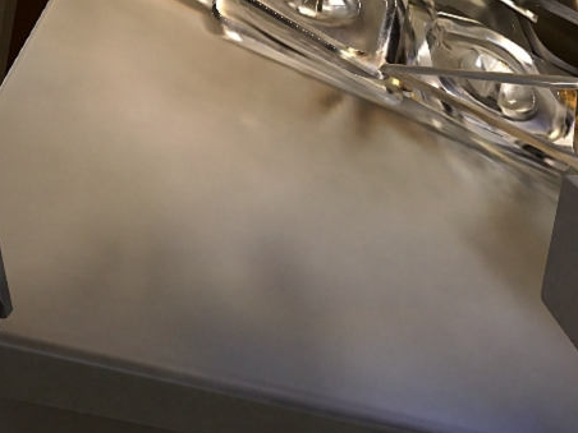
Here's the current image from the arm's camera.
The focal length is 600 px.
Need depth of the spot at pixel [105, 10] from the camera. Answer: Estimated at 0.358 m.
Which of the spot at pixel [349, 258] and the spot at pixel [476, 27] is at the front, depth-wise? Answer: The closer one is the spot at pixel [349, 258].
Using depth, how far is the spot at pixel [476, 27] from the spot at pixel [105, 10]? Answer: About 0.376 m, straight-line.
